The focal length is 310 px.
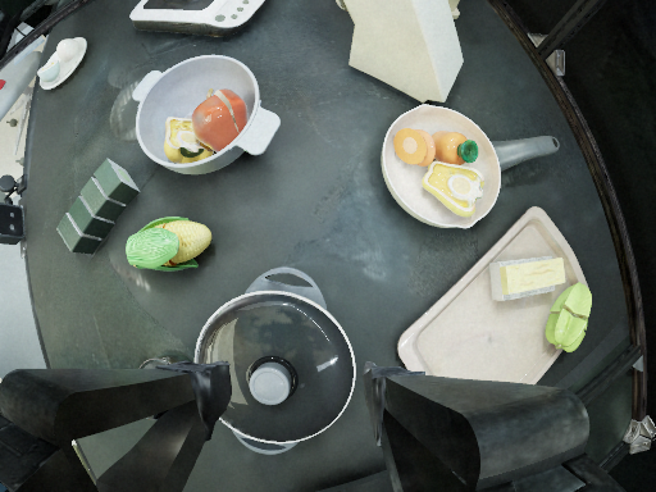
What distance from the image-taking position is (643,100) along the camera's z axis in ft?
0.604

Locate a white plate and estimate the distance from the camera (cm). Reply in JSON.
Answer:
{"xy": [63, 74], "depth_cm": 28.7}

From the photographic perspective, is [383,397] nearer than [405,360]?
Yes

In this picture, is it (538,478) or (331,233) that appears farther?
(331,233)

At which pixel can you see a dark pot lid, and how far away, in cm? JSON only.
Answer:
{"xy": [299, 346], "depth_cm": 19.6}

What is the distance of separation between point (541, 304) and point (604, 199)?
0.603 feet

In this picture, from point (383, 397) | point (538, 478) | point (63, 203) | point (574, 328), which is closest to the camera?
point (538, 478)

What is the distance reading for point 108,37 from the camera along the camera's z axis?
0.299 metres

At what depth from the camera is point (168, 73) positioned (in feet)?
0.767

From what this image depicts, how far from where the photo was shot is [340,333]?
20.2 cm

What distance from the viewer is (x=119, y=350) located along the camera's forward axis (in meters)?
0.253

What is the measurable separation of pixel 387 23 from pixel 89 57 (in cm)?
42.3

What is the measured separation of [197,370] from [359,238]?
0.681 ft

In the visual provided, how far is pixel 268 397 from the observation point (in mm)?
174

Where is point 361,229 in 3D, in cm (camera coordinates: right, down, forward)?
(3.0, -1.4, 27.4)

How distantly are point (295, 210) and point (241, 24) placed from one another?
235 mm

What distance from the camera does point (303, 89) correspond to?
290mm

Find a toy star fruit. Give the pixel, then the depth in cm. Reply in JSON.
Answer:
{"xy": [572, 332], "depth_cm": 22.7}

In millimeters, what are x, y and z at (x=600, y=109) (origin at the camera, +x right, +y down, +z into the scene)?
(348, -174, 255)

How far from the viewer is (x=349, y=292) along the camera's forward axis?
26.7cm
